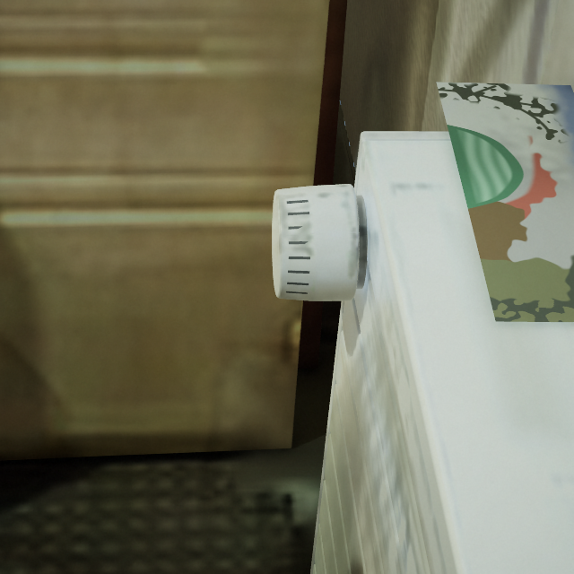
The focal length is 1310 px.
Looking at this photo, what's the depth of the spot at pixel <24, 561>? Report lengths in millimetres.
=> The camera is 1226 millimeters from the spot at pixel <24, 561>.
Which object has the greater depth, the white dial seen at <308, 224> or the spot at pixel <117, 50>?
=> I think the spot at pixel <117, 50>.
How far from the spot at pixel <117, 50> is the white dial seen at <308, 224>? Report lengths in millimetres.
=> Best guess: 417 millimeters.
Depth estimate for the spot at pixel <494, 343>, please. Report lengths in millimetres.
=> Maybe 572 millimeters.
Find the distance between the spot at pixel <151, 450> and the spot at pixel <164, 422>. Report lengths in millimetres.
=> ~43 millimeters
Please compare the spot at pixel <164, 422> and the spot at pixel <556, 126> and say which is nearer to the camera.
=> It looks like the spot at pixel <556, 126> is nearer.
